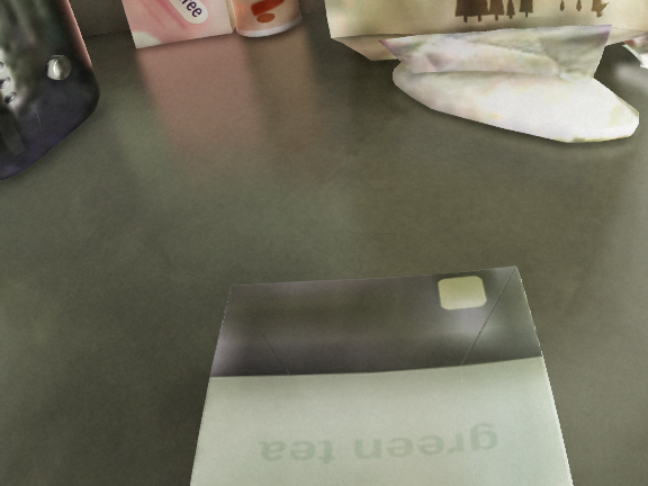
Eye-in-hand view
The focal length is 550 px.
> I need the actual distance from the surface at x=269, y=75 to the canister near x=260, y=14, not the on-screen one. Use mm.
100
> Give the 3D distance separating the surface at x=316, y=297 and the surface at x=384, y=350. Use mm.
26
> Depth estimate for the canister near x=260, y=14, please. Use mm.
512
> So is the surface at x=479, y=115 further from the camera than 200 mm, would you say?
yes
